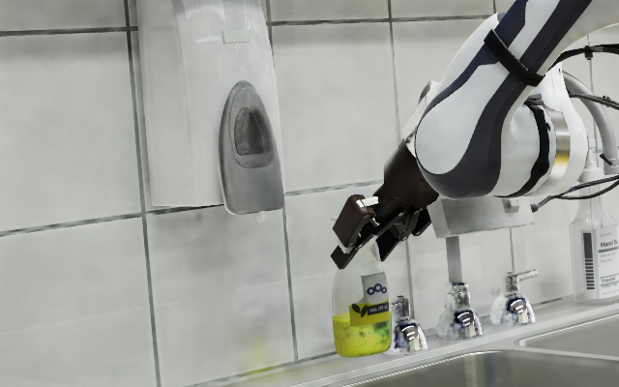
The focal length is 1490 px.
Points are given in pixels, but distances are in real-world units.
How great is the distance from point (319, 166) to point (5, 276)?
448mm

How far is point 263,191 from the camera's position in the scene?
159.9cm

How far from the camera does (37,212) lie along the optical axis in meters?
1.541

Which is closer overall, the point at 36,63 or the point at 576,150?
the point at 576,150

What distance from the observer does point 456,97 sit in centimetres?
136.7

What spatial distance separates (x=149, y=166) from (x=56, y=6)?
0.667 feet

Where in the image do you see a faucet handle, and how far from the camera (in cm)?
[514, 281], 191.2 cm

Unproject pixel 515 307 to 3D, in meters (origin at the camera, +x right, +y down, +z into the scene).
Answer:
(0.261, 0.145, 1.901)

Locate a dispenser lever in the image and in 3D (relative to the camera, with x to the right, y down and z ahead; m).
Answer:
(239,152), at (-0.074, -0.043, 1.580)

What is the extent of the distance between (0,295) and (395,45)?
638 millimetres

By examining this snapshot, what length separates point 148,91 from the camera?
63.86 inches

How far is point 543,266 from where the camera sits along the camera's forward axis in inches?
82.23

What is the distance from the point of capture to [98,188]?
1591 mm

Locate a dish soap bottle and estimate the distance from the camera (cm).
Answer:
(353, 340), 163.4 cm

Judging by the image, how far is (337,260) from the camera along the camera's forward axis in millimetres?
1634

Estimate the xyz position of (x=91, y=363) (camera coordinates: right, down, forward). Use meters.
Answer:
(-0.231, 0.180, 1.585)

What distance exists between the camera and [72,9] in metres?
1.569

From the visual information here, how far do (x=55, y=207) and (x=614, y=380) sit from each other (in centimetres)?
64.8

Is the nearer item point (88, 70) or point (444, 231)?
point (444, 231)

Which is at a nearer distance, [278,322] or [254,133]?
[254,133]
